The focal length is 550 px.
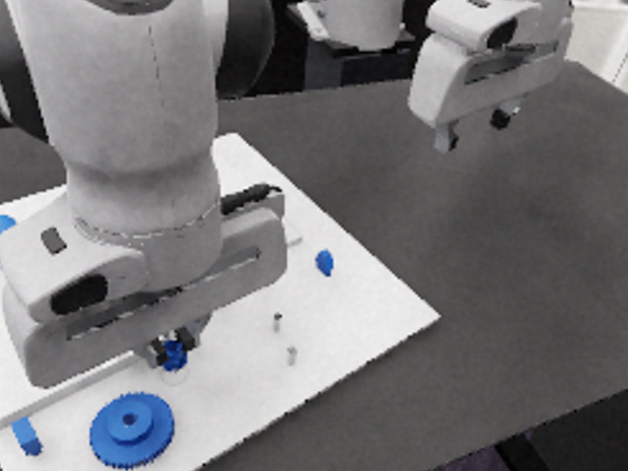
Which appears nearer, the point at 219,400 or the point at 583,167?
the point at 219,400

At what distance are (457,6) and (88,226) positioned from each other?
364 millimetres

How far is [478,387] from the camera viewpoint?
0.486m

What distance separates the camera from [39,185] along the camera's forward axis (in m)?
0.644

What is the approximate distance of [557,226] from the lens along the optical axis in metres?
0.670

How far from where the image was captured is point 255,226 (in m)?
0.387

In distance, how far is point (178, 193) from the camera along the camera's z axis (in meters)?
0.296

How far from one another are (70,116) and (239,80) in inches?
5.74

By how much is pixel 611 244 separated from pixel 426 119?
306 millimetres

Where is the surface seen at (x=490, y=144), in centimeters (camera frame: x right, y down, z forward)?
(25.5, -12.9, 79.8)

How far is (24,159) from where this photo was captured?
2.225 feet

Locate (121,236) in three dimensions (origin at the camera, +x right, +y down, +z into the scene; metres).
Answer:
(-0.105, 0.001, 0.299)

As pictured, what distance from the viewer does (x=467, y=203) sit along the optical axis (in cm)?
68.9

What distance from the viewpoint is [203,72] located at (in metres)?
0.269

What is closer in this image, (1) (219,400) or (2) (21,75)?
(2) (21,75)

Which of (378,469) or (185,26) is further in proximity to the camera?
(378,469)

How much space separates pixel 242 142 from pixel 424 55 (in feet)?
0.994
